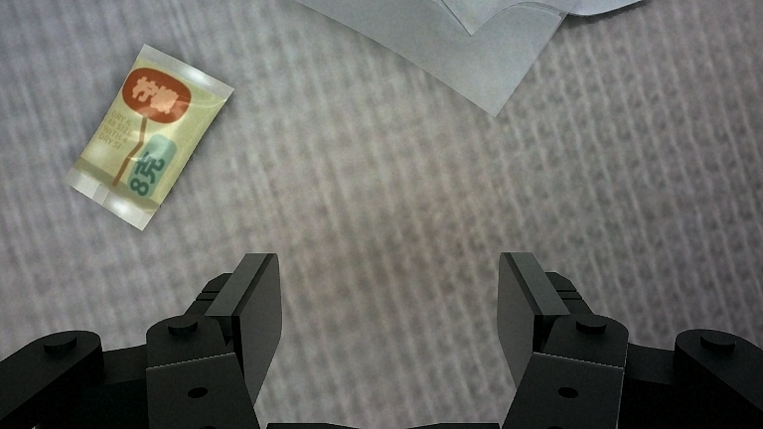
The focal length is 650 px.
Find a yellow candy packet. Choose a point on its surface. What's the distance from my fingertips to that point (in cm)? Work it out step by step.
Where the fingertips would meet: at (388, 296), depth ≈ 15.3 cm
Yellow candy packet: at (141, 146), depth ≈ 25.0 cm
Forward = object depth - fingertip depth = 25.0 - 15.3 = 9.7 cm
Right of the fingertips ≈ -9.4 cm
Down from the fingertips ≈ -4.5 cm
Distance = √(forward² + right² + down²) = √(9.7² + (-9.4)² + (-4.5)²) = 14.2 cm
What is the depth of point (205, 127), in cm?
25.6
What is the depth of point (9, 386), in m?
0.094
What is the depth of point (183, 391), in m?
0.083
